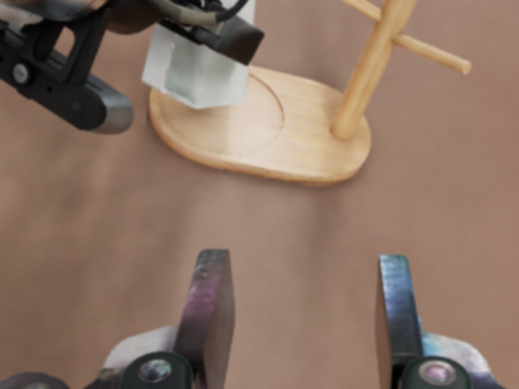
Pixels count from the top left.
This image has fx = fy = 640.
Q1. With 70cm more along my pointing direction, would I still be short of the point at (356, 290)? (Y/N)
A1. N

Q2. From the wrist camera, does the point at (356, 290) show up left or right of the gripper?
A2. right

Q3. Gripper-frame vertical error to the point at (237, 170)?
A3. 16.1cm down

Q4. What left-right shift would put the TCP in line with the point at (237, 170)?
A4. 7.4cm left

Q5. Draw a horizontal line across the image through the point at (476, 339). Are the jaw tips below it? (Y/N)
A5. N

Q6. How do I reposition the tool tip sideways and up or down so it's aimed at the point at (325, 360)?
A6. 0.7cm right and 25.8cm down

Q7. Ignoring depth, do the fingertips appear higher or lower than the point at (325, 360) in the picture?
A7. higher

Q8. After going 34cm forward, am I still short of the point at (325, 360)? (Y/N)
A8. N

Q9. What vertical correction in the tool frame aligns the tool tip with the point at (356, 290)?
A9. 23.7cm down

